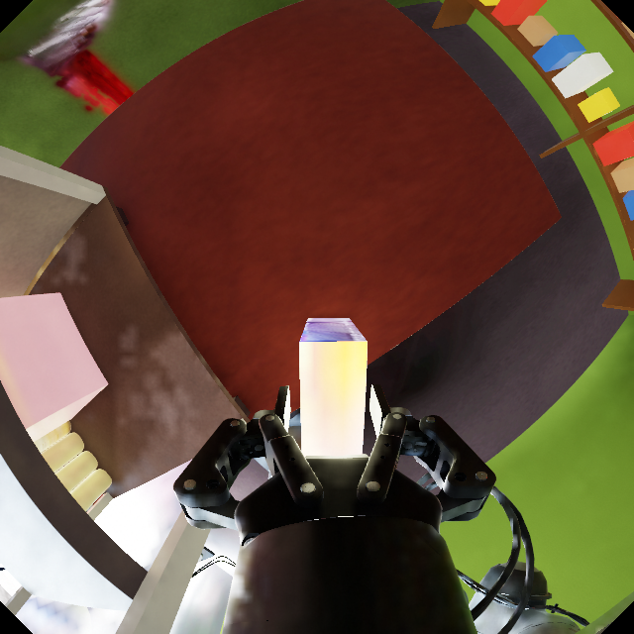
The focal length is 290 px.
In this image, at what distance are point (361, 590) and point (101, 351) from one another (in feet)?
1.079

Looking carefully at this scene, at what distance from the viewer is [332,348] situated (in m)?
0.183

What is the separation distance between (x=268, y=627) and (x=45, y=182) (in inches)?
12.39

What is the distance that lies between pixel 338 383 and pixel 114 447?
0.300m

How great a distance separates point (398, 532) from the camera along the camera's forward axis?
0.062 metres

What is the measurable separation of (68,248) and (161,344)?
17.2 centimetres

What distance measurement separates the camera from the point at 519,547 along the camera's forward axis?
3.77 inches

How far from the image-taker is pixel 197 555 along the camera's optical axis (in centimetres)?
11.2

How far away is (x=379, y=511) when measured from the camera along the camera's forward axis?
9.3cm

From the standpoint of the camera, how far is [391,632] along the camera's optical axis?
3.3cm

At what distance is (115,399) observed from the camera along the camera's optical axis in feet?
0.876

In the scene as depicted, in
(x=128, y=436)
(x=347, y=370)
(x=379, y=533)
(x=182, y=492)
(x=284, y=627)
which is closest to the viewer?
(x=284, y=627)

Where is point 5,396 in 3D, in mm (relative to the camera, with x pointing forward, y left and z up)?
(77, 146, -37)

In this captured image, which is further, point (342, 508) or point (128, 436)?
point (128, 436)

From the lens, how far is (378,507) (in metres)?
0.095

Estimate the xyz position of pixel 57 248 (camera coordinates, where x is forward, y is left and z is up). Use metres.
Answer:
(0.246, 0.309, 0.082)

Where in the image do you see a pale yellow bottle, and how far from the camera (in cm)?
(58,458), 22.3 cm

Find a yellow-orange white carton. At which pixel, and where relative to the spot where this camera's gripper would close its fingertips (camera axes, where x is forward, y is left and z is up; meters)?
(342,379), offset (-0.016, -0.007, 0.014)
